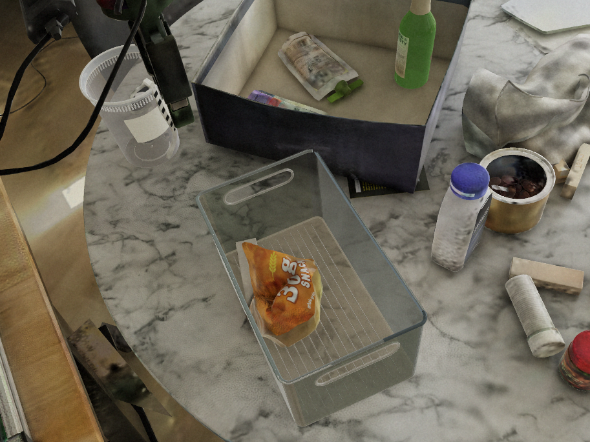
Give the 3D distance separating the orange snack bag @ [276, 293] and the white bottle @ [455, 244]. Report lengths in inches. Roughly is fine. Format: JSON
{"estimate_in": 8}

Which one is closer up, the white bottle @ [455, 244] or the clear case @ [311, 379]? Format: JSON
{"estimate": "clear case"}

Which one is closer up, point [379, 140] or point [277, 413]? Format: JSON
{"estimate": "point [277, 413]"}

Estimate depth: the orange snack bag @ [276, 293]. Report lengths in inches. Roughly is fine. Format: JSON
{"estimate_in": 27}

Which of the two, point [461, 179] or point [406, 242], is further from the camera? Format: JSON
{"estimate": "point [406, 242]"}

